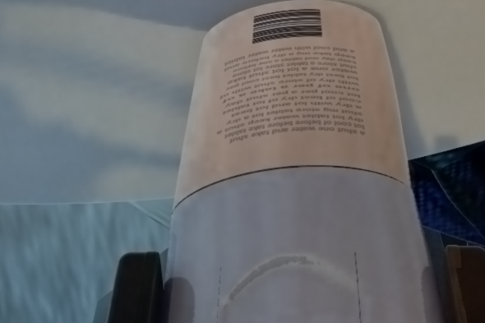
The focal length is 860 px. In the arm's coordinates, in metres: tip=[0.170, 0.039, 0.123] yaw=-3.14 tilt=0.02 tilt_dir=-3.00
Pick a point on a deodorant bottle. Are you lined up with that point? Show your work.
Deodorant bottle: pixel (306, 103)
Spot straight below the gripper: (298, 40)
Gap right in the image ≈ 0.001 m
Gap up in the image ≈ 0.012 m (measured in the arm's xy plane; from this camera angle, the point appears below the landing spot)
Image right, in the arm's axes = (cos(yaw), sin(yaw)) = (cos(-3.14), sin(-3.14)) = (-1.000, -0.002)
Image up, in the arm's axes = (-sin(yaw), cos(yaw)) = (0.002, -1.000)
Move = gap right × image right + gap up × image up = 0.001 × (-1.000, -0.002) + 0.012 × (0.002, -1.000) = (-0.001, -0.012) m
Goal = tip + move = (0.170, 0.039) + (-0.001, -0.012) = (0.169, 0.027) m
Length of the move = √((-0.001)² + (-0.012)²) = 0.012 m
Lined up (within 0.02 m)? 0.012 < 0.02, so yes
